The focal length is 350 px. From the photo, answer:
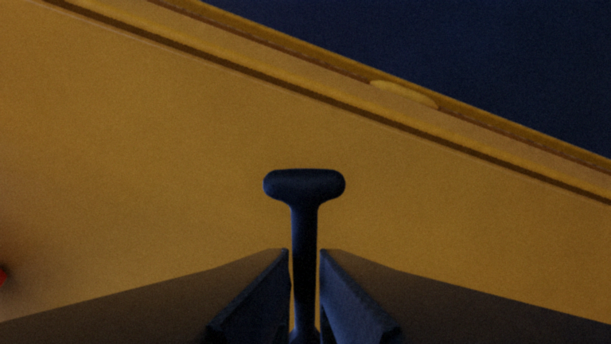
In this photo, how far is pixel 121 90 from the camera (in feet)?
0.40

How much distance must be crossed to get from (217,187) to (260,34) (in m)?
0.07

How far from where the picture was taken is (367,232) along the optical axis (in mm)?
142

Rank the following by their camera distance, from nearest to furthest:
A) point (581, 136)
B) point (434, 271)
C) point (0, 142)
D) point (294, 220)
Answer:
point (294, 220)
point (0, 142)
point (434, 271)
point (581, 136)

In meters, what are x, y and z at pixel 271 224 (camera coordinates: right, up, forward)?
(-0.013, -0.021, 0.139)

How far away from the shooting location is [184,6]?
0.498 feet

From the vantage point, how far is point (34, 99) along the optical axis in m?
0.12

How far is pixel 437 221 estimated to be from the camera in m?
0.14

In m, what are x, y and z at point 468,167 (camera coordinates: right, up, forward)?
(0.064, 0.002, 0.138)

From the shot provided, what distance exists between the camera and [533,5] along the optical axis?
0.874 ft

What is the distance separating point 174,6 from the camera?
0.15 meters

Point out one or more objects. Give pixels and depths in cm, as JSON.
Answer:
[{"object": "small black rod", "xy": [276, 185], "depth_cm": 6.3}]

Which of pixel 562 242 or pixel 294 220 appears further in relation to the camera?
pixel 562 242

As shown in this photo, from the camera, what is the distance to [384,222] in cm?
14.2

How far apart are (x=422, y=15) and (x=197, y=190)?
231 mm

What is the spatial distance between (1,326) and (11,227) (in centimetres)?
15.6

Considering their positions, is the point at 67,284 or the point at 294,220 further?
the point at 67,284

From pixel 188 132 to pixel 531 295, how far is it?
16.2cm
